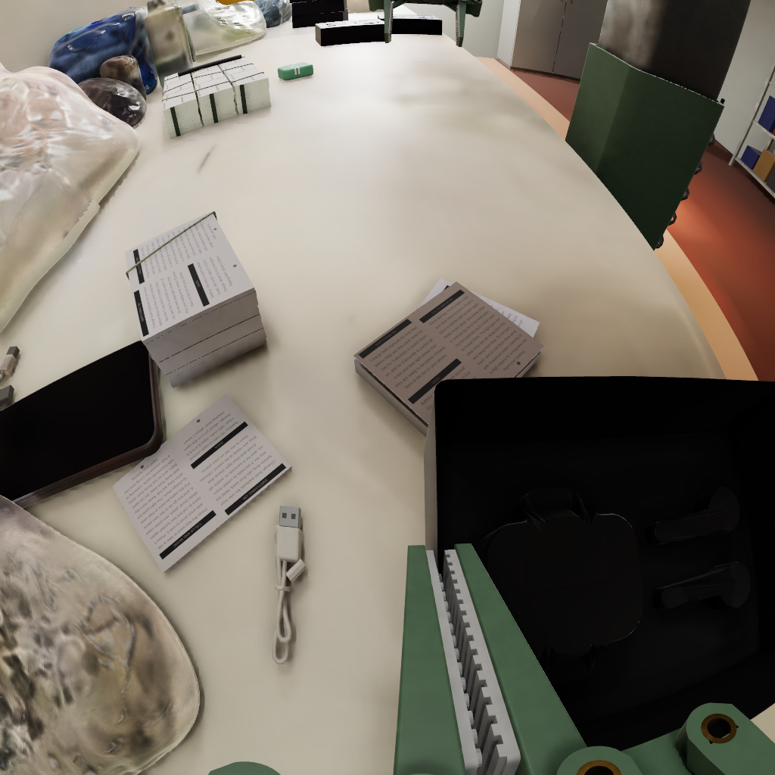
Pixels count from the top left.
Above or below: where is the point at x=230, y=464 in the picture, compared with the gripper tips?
Above

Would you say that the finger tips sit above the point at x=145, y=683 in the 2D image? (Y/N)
Y

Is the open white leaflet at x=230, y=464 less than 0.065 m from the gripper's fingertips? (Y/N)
N

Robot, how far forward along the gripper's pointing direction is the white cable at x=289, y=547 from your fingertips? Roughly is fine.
Around 6 cm

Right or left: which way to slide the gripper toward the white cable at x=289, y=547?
Left

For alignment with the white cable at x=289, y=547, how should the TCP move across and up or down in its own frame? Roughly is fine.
Left 6 cm and down 2 cm

